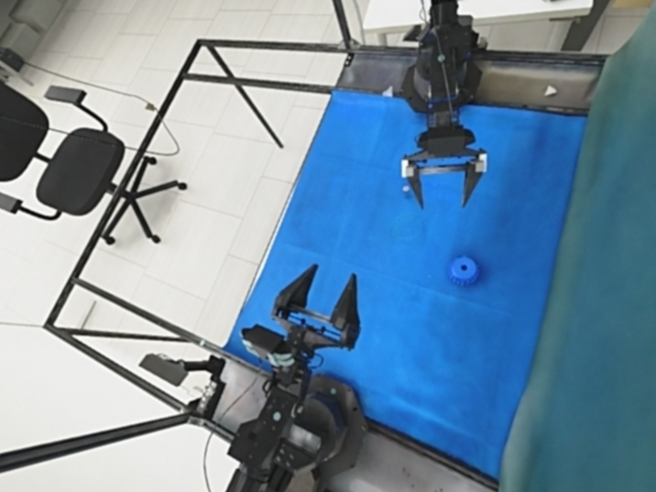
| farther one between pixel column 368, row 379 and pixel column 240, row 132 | pixel column 240, row 132 |
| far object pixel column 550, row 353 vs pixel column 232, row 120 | pixel column 232, row 120 |
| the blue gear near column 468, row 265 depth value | 77.4 cm |
